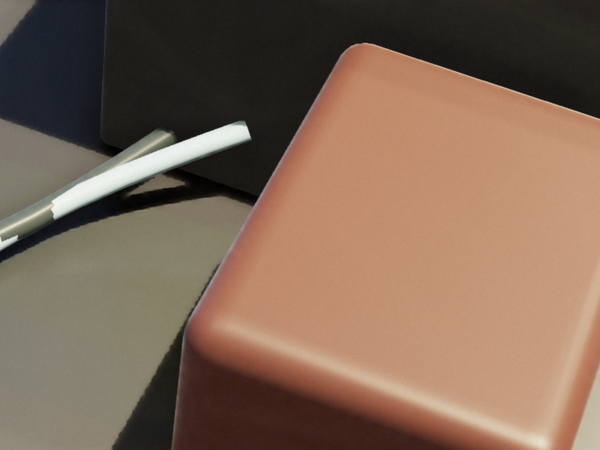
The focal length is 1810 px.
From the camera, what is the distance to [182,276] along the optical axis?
1.434 ft

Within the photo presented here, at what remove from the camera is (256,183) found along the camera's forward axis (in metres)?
0.454

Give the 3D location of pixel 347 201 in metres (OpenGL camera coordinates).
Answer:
(0.009, 0.005, -0.350)

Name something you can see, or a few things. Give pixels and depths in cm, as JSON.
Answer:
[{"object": "cable", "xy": [191, 148], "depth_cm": 44.0}]

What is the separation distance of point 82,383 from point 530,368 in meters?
0.125

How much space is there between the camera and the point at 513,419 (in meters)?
0.317

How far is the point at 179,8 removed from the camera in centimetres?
42.5

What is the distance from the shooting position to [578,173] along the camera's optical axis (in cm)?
36.3

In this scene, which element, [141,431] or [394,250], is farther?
[141,431]

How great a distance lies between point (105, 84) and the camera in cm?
45.0

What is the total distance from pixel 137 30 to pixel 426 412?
154 millimetres

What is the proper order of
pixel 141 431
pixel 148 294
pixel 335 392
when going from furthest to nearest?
pixel 148 294
pixel 141 431
pixel 335 392

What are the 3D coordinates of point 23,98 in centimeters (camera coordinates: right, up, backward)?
(-7.3, 3.3, -47.5)

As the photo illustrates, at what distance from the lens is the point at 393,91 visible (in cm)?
37.4

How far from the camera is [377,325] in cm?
32.8

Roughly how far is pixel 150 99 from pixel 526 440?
0.168 m

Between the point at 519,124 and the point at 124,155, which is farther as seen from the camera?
the point at 124,155

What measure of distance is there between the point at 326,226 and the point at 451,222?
2.5 centimetres
